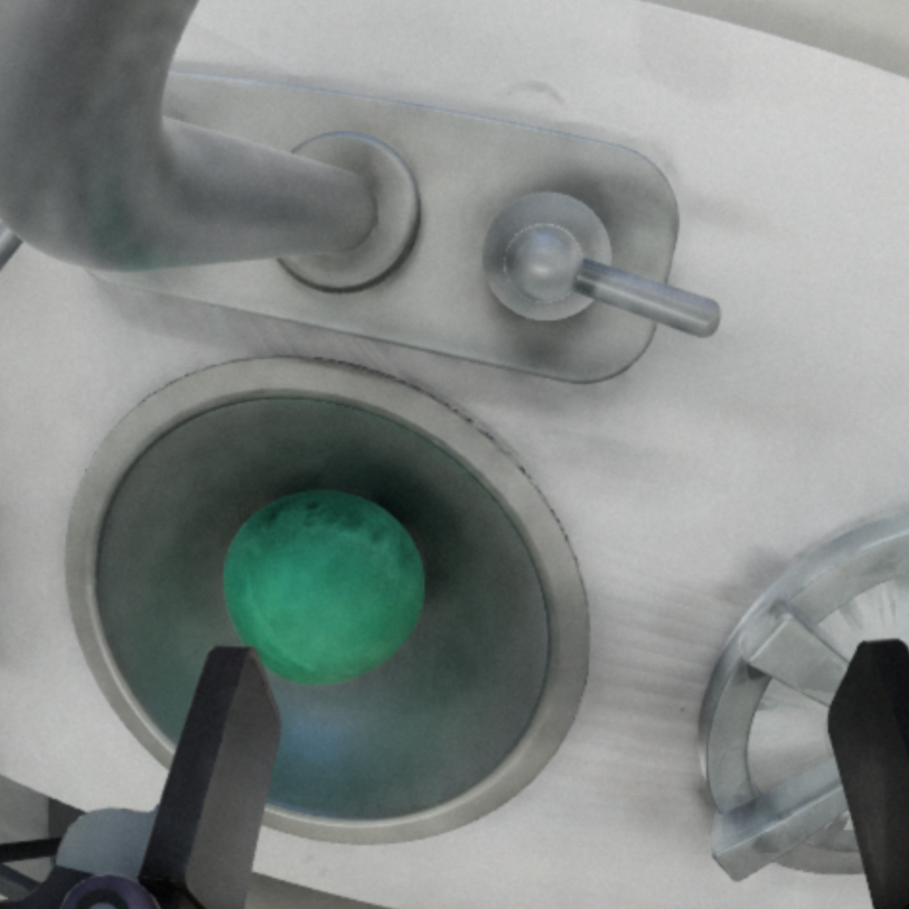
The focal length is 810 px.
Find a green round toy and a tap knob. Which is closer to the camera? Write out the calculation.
Green round toy: at (336, 550), depth ≈ 22.7 cm
Tap knob: at (541, 265), depth ≈ 13.3 cm
Comparison: 13.3 < 22.7
Closer: tap knob
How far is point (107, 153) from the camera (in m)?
0.06
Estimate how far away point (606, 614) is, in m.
0.22
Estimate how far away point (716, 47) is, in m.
0.19
